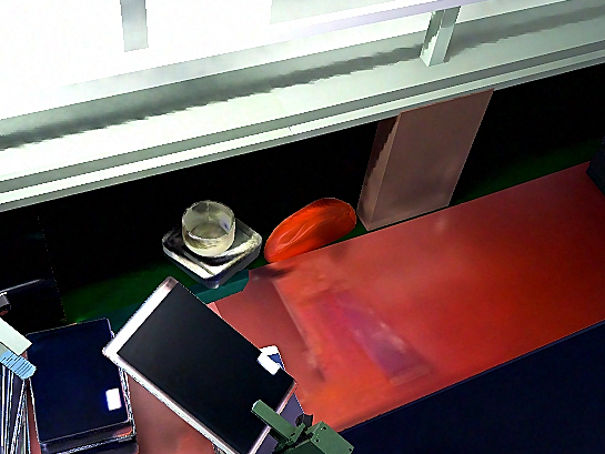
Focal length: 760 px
Q: How far away from the viewer does the whitish pot at 201,232 sit? In metres, please.
A: 1.72 m.
Q: Which is closer to where the photo was taken from, the surface at 189,29 or the surface at 603,74?
A: The surface at 189,29.
Q: how much farther is the surface at 412,165 compared to the long rail at 163,140
In metres, please.
A: 0.35 m.
